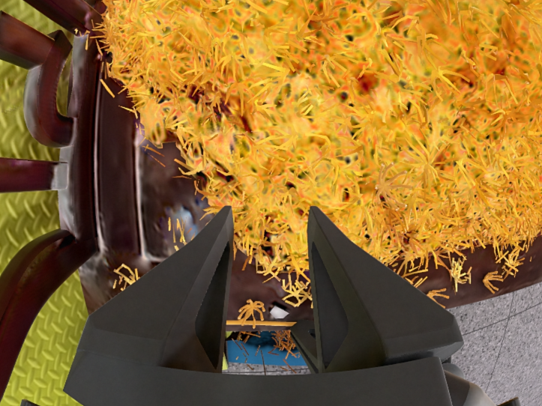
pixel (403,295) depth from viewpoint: 6 centimetres
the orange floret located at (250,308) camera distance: 22 centimetres
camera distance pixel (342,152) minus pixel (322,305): 7 centimetres
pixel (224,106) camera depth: 19 centimetres
